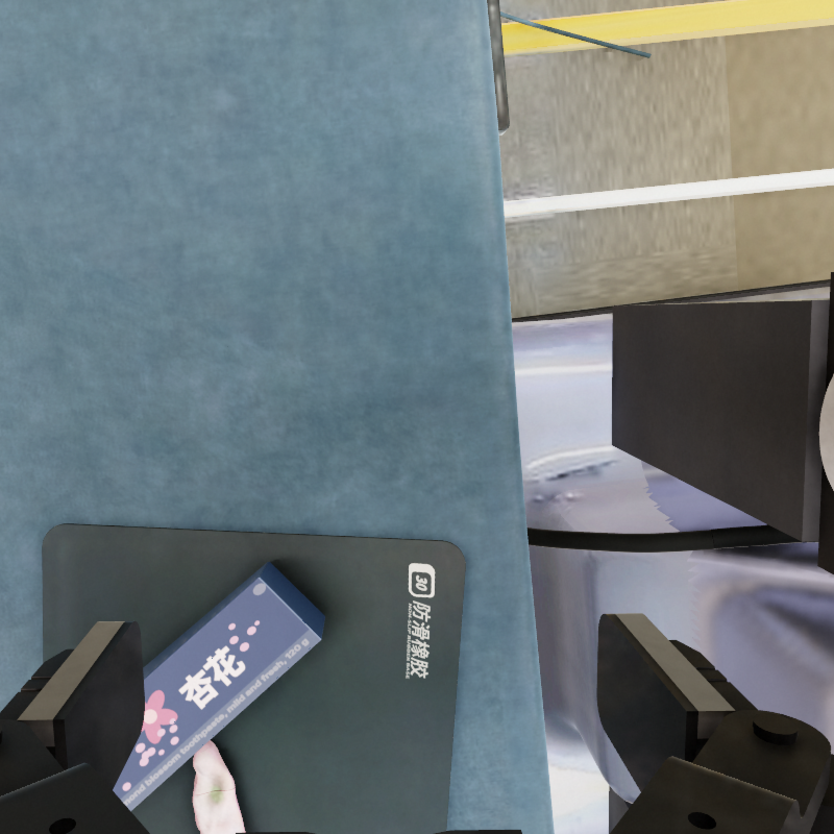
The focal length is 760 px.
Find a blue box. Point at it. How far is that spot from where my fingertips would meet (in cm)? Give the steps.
Where the fingertips would meet: pixel (368, 651), depth ~ 14.9 cm
Blue box: pixel (206, 655), depth ~ 41.6 cm
Ahead = object depth - fingertip depth = 41.6 - 14.9 = 26.7 cm
Right of the fingertips ~ -7.8 cm
Down from the fingertips ~ 8.4 cm
Straight-line distance = sqrt(ahead**2 + right**2 + down**2) = sqrt(26.7**2 + (-7.8)**2 + 8.4**2) = 29.1 cm
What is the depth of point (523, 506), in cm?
44.7
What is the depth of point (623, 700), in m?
0.128
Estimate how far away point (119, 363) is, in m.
0.437
